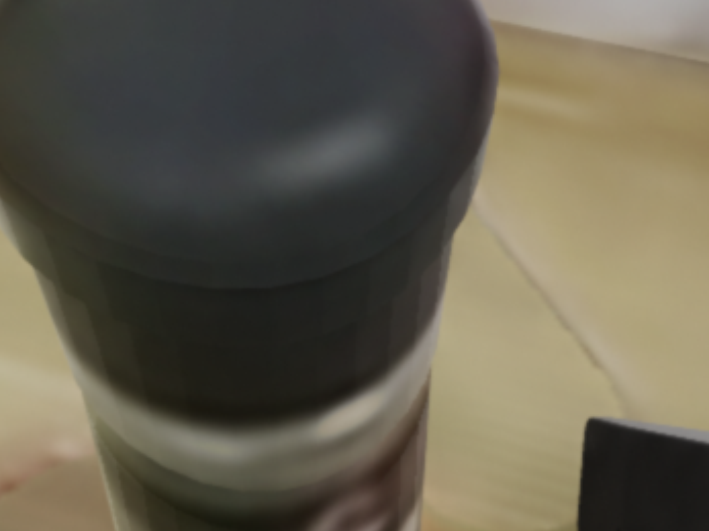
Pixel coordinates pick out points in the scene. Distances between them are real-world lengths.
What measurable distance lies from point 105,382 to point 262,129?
2.6cm

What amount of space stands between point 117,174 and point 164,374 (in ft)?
0.05

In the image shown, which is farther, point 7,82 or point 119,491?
point 119,491

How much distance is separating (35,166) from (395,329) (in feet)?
0.10

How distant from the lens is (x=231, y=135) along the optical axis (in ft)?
0.27

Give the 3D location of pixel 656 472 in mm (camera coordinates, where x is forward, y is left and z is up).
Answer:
(100, -25, -17)

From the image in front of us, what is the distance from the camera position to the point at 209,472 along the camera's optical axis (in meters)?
0.10

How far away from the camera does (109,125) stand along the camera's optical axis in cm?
8.3

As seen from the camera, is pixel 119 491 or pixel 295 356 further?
pixel 119 491

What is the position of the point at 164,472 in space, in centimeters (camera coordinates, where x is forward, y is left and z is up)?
(10.6, 1.7, -1.8)

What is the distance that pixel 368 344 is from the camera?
0.09 meters

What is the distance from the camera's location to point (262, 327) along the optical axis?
0.259ft

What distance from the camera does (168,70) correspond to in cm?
8.7

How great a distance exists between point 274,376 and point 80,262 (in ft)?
0.06

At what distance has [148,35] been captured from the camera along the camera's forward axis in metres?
0.09

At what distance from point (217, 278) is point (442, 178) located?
1.8cm

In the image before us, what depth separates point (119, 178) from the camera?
3.11 inches

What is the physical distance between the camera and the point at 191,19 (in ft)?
0.30

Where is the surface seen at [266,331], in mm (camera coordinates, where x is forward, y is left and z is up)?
(79, 6, -4)

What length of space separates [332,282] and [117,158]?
0.056ft
